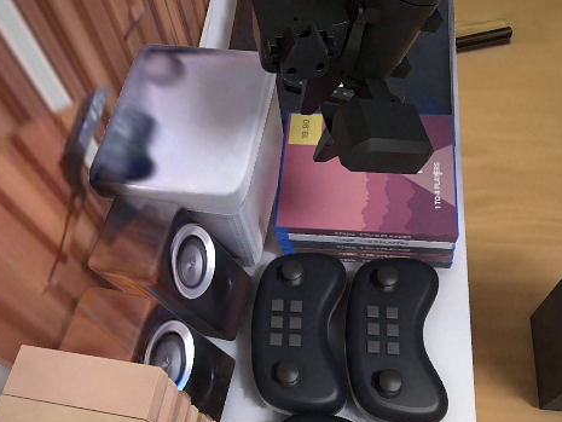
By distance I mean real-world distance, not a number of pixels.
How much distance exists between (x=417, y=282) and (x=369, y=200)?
88 mm

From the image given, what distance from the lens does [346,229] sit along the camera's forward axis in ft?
1.701

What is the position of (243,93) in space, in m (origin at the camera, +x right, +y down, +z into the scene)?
(-0.033, -0.103, 0.496)

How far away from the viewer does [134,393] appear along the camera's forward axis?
0.268 meters

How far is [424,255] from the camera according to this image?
0.548 m

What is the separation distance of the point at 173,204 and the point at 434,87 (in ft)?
1.062

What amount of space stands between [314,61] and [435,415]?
31.0cm

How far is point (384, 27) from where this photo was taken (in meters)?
0.358

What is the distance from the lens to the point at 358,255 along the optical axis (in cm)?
56.4

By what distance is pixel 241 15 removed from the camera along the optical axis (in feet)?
2.273

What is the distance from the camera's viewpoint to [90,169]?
47.8 cm

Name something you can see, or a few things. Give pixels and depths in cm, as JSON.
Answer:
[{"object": "wooden block", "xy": [117, 386], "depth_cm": 27.1}, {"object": "black game controller", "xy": [387, 363], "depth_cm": 49.1}, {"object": "game case", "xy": [364, 241], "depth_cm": 53.5}, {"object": "speaker", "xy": [175, 266], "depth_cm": 45.7}]

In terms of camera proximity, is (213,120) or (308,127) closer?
(213,120)

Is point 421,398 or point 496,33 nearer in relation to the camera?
point 421,398

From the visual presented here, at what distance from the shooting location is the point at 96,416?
0.867 ft

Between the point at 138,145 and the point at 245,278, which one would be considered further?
the point at 245,278

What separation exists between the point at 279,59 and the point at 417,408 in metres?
0.307

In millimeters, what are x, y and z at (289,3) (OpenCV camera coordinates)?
(5, -134, 367)
